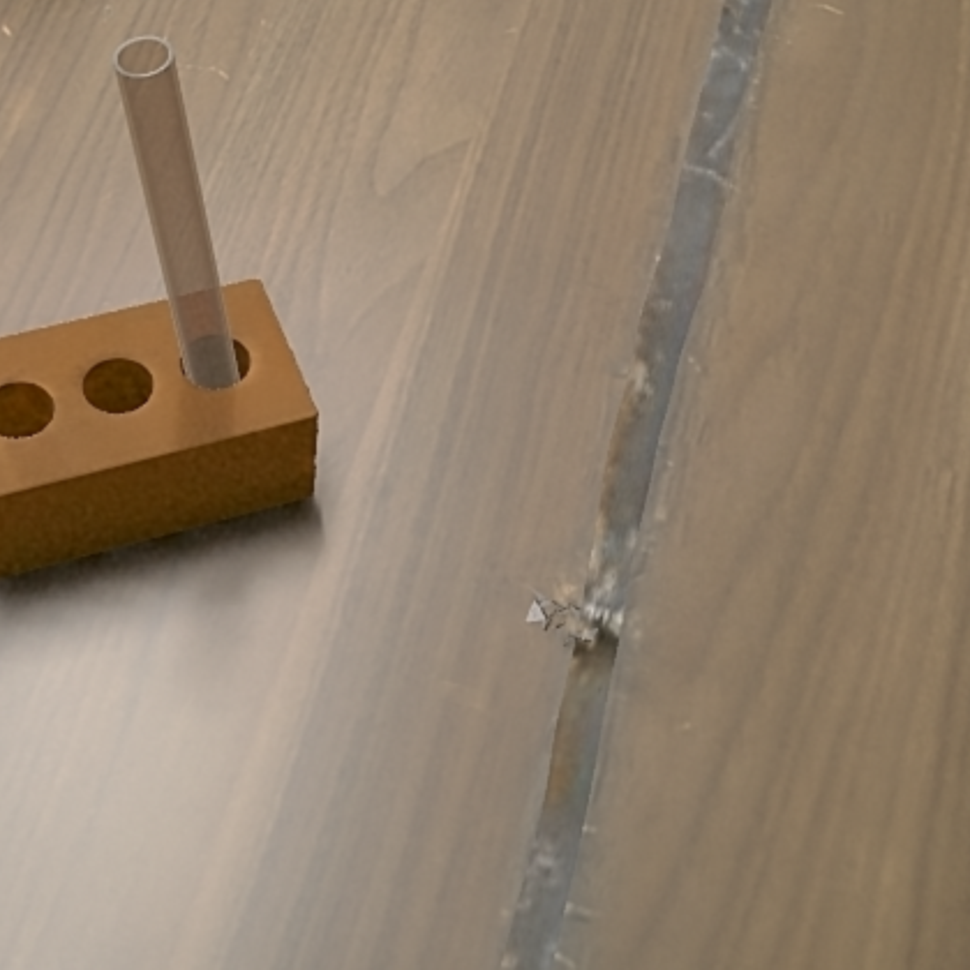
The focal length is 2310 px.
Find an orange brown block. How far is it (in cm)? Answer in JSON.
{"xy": [47, 398], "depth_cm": 64.1}
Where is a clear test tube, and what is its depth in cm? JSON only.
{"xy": [167, 174], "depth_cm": 58.7}
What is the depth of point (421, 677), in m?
0.633
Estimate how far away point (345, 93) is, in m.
0.782
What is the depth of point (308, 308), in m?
0.718
